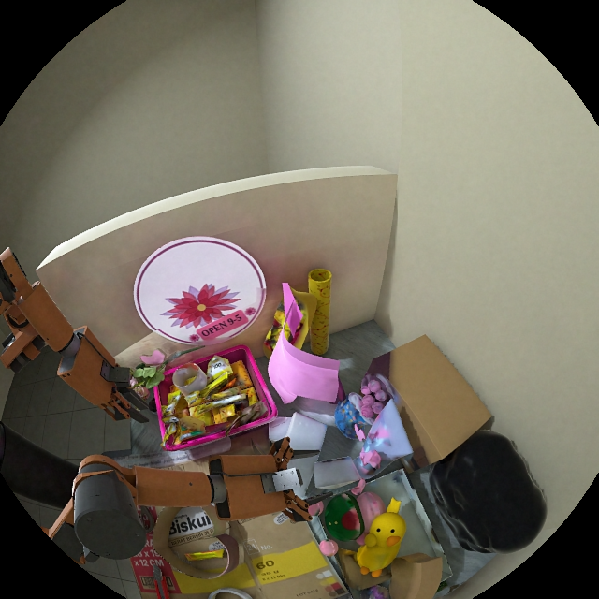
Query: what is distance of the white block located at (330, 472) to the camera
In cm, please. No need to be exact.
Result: 37
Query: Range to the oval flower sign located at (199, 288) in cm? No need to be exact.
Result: 46
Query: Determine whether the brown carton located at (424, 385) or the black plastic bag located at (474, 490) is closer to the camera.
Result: black plastic bag
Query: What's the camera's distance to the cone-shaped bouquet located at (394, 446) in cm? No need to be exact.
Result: 33
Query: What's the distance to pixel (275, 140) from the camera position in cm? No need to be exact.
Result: 120
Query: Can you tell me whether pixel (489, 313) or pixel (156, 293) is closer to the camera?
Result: pixel (489, 313)
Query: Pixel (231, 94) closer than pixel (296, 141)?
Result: Nope
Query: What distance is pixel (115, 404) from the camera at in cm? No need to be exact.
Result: 26
